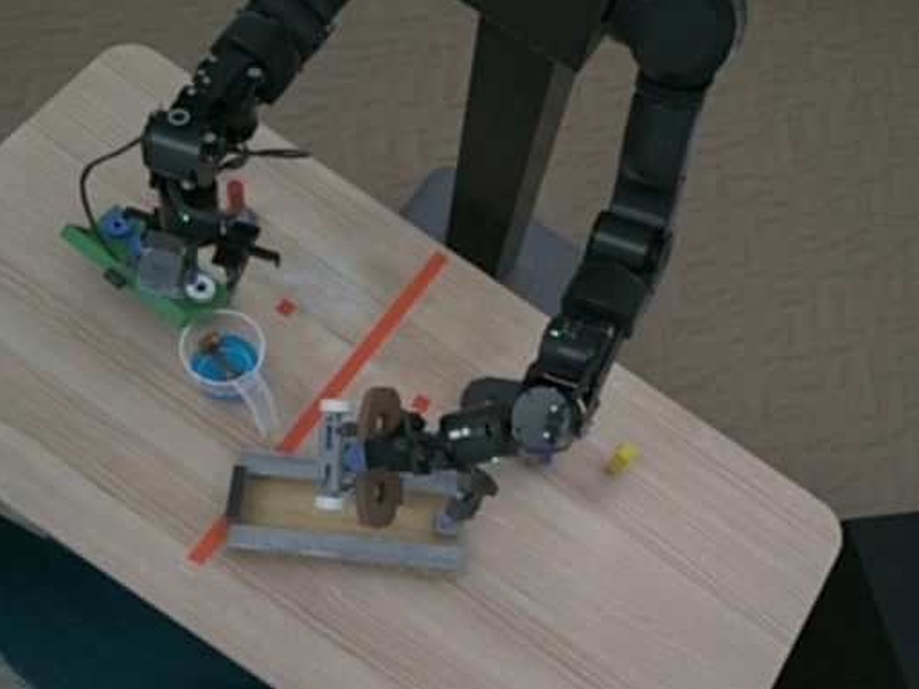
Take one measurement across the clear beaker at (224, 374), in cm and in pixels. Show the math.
Actual span ≈ 7.4 cm
Opposite edges: (194, 380), (260, 368)
Span in the image = √((260 − 194)² + (380 − 368)²) = 67 px
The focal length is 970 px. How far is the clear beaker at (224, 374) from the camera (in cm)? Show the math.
Depth = focal length × actual span / span in the image = 970 × 7.4 / 67 = 107.1 cm
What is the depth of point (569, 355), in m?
0.94
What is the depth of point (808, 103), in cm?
249.8
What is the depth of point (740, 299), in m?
2.27
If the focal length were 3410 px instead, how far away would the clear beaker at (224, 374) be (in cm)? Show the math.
Depth = focal length × actual span / span in the image = 3410 × 7.4 / 67 = 376.6 cm
